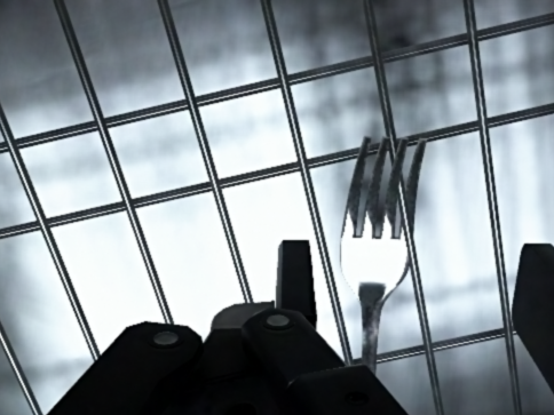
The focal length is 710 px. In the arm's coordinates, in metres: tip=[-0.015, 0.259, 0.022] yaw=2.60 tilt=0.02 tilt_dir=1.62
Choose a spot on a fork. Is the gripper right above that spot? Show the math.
Fork: pixel (386, 261)
Where the gripper would land: (368, 171)
Error right in the image ≈ 0.004 m
Error up in the image ≈ -0.021 m
Image right, in the arm's axes = (cos(yaw), sin(yaw)) = (cos(2.60), sin(2.60)) = (-0.857, 0.516)
Image up, in the arm's axes = (-sin(yaw), cos(yaw)) = (-0.516, -0.857)
Move = error right × image right + error up × image up = 0.004 × (-0.857, 0.516) + (-0.021) × (-0.516, -0.857) = (0.007, 0.020) m
Target = tip + move = (-0.015, 0.259) + (0.007, 0.020) = (-0.008, 0.279) m
Length of the move = √(0.007² + 0.020²) = 0.021 m
Lined up (within 0.02 m)? 0.021 ≥ 0.02, so no
